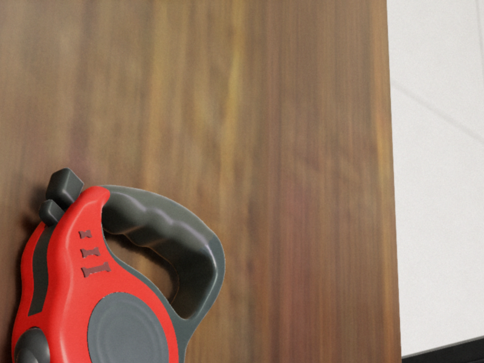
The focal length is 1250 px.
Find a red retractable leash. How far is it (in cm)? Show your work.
Location: (81, 332)
Opposite edges: (20, 302), (184, 362)
Span in the image = √((184 - 20)² + (362 - 302)²) = 175 px
Physical span ≈ 7.5 cm
Distance from the camera = focal length × physical span / span in the image = 1250 × 7.5 / 175 = 53.6 cm
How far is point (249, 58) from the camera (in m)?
0.687
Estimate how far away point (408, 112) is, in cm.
234.6
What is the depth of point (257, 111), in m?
0.678
